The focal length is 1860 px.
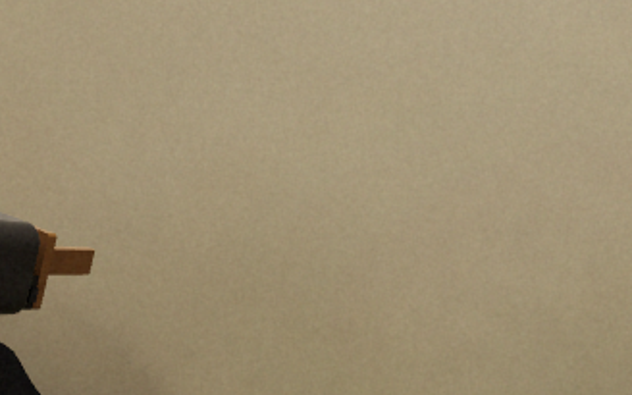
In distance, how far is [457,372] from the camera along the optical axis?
4.113 feet

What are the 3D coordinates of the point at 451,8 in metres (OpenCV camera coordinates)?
(0.085, -0.118, 1.165)

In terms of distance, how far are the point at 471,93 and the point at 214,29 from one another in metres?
0.197

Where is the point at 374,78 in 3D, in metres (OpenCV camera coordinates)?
(0.038, -0.078, 1.213)

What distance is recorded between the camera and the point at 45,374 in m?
1.472

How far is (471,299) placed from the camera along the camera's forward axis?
1.229m

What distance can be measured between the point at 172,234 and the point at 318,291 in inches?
4.97

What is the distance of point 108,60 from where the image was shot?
1.332 meters

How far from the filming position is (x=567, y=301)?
1189mm

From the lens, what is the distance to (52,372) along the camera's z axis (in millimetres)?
1467

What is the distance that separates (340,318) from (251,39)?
0.203 meters

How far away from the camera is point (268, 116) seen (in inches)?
50.00

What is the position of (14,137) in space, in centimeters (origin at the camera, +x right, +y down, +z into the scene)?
(-23.0, -4.5, 140.8)

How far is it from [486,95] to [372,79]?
82 mm

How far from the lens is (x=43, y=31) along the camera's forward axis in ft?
4.453

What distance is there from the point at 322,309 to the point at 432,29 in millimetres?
230

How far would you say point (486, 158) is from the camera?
1.187 metres
